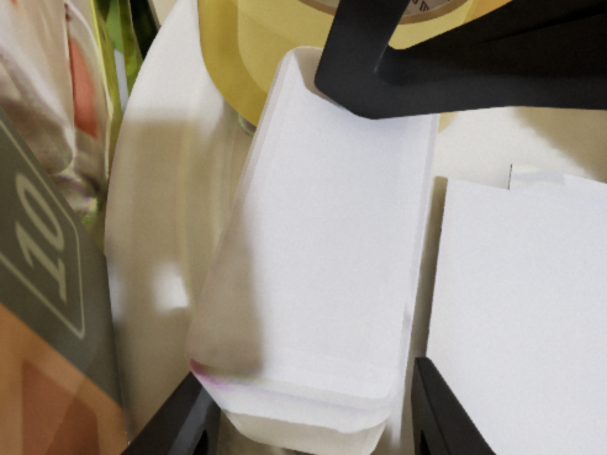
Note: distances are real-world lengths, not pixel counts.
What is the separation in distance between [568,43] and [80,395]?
11.4cm

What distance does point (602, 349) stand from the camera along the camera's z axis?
15.8cm

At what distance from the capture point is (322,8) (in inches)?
6.36

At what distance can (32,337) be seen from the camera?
10.6cm

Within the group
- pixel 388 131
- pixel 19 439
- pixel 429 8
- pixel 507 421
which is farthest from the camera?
pixel 429 8

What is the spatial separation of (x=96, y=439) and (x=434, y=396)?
7.2 cm

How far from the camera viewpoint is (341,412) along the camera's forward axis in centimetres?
9.7

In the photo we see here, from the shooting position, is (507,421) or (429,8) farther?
(429,8)

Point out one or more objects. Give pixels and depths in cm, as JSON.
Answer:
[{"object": "white box", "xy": [280, 376], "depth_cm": 9.5}]

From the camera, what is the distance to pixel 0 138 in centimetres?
11.4

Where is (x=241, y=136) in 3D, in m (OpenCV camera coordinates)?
(-0.023, -0.034, 0.213)

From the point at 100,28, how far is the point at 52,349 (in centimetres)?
18.1

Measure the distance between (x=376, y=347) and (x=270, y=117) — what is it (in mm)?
53

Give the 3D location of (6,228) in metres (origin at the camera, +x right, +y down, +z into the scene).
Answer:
(-0.053, 0.000, 0.106)

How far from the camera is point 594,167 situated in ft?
0.650

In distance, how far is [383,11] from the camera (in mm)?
88

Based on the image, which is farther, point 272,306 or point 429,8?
point 429,8

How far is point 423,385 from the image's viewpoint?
4.45 inches
